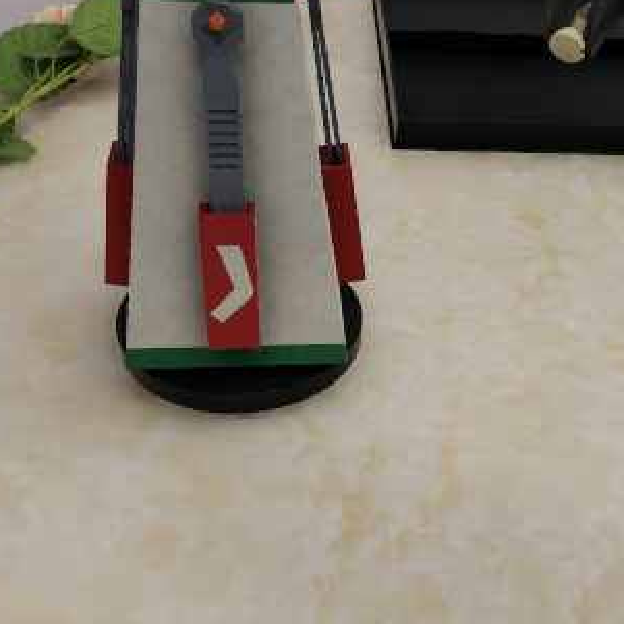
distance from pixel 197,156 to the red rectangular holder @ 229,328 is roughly 68 mm
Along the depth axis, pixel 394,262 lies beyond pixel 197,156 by 144 mm.
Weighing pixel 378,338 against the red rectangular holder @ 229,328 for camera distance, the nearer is the red rectangular holder @ 229,328.
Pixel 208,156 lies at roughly 333 mm from the camera.
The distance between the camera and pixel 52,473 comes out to 370 mm.
